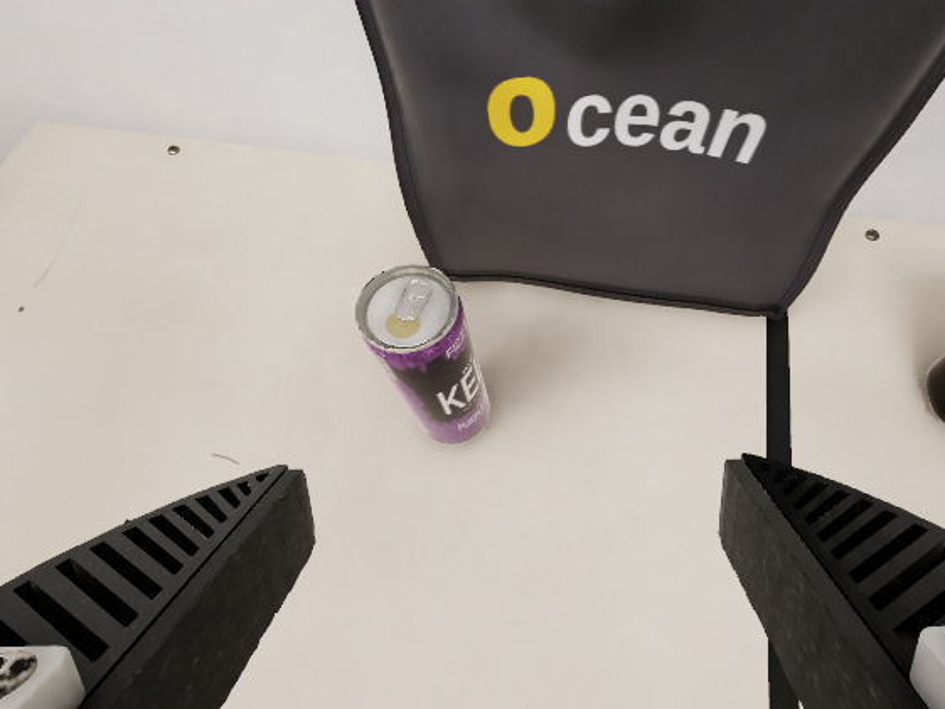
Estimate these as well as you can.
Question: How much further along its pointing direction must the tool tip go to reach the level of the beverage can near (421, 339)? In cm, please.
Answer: about 15.5 cm

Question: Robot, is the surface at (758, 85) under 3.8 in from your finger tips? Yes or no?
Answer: no

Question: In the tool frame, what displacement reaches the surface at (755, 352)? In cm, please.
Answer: right by 18.2 cm / down by 5.6 cm / forward by 30.6 cm

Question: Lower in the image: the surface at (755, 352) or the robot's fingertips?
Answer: the robot's fingertips

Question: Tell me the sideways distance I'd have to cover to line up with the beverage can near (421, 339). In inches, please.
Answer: left by 2.2 in

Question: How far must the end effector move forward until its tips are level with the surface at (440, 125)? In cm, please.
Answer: about 20.3 cm

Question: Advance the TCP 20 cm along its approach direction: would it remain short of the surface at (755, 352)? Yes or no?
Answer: yes

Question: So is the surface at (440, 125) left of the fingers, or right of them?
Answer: left

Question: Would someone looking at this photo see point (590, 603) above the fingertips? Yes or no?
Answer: no

